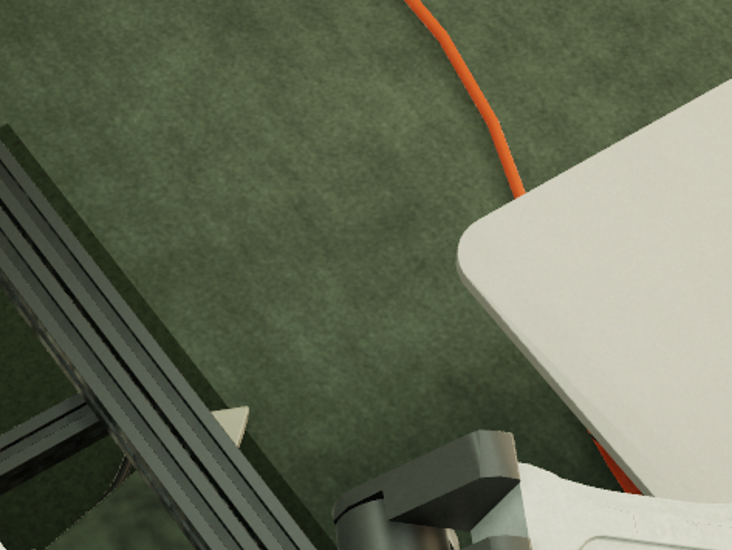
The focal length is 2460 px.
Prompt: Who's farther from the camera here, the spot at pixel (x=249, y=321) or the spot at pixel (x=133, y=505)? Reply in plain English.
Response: Seen from the camera, of the spot at pixel (x=249, y=321) and the spot at pixel (x=133, y=505) the further one is the spot at pixel (x=249, y=321).

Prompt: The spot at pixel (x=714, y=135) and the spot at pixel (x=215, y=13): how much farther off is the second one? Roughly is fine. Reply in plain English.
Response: Relative to the camera, the spot at pixel (x=215, y=13) is deeper than the spot at pixel (x=714, y=135) by 2 ft.

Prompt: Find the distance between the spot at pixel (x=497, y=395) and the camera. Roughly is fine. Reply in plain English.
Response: The camera depth at the spot at pixel (x=497, y=395) is 9 ft.

